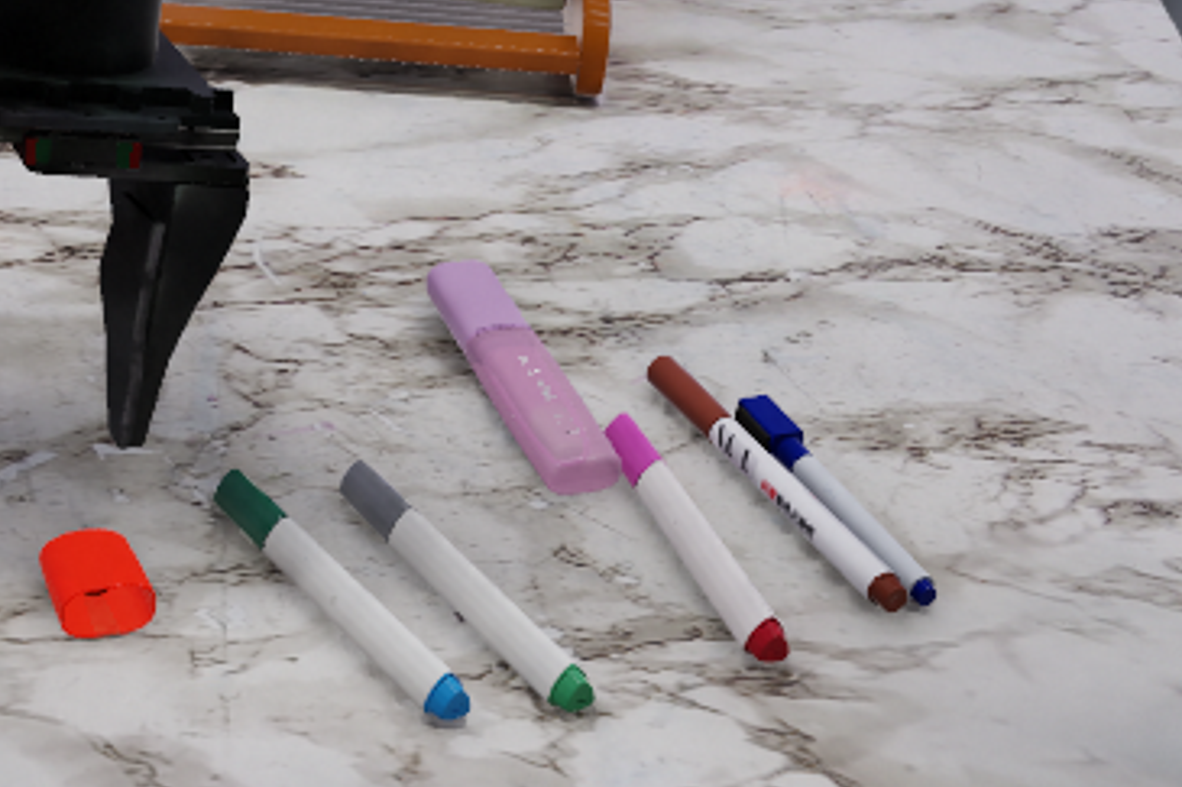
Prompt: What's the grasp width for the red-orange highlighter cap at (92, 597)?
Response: 2.6 centimetres

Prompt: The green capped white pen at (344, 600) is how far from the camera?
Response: 73.4 centimetres

